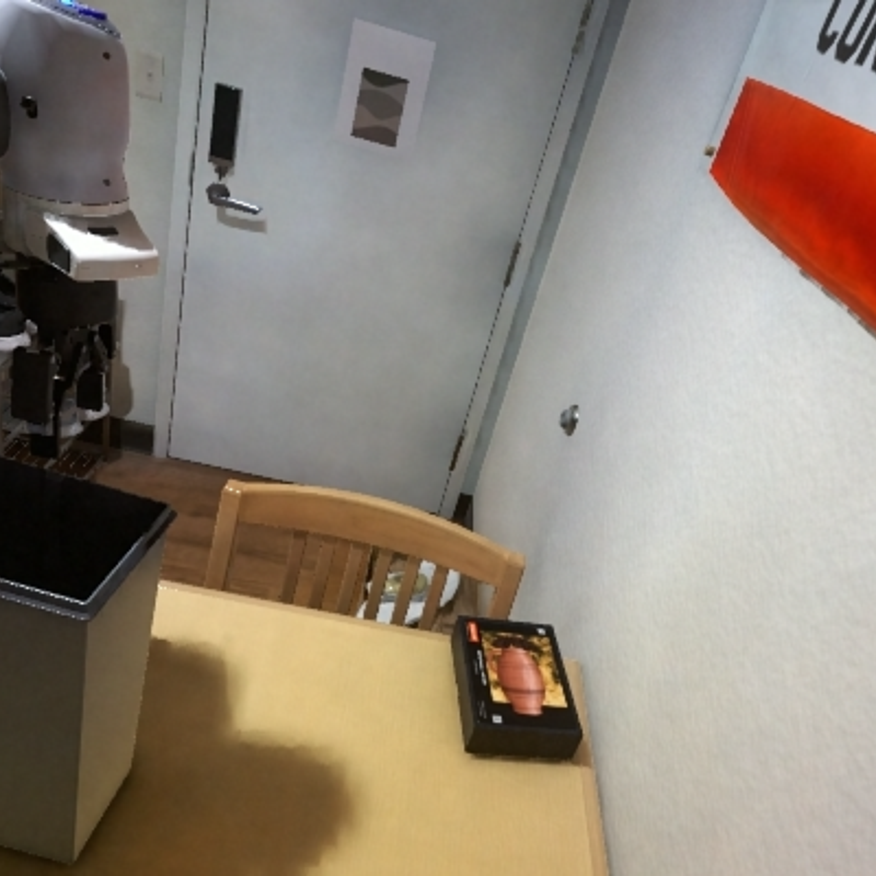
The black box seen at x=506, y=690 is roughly 14.9 centimetres across.
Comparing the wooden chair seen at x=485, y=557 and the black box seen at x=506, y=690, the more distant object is the wooden chair.
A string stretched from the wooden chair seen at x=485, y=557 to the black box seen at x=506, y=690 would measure 23.2 centimetres.
